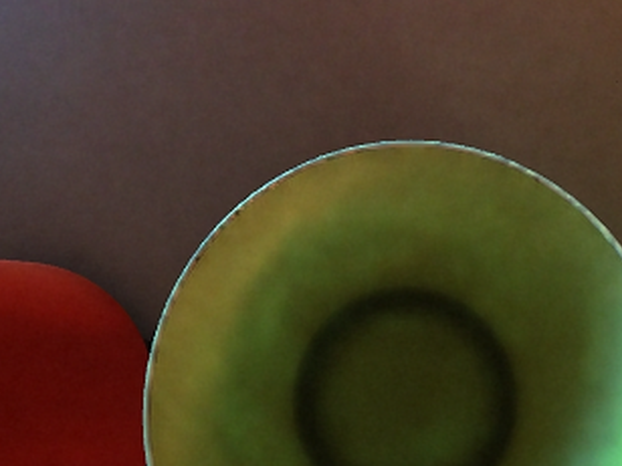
From the camera's point of view, is the point at [336, 404] more than 43 cm away? Return a boolean. false
depth of the point at [408, 37]
Answer in centimetres. Roughly is fine. 22 cm
Estimate the camera's range to the point at [190, 65]. Answer in centimetres. Roughly is fine. 22 cm
Need depth of the point at [354, 352] from the camera. Answer in centimetres. Roughly is fine. 20 cm
Which of the point at [517, 350] and the point at [182, 101] is at the front, depth-wise? the point at [517, 350]
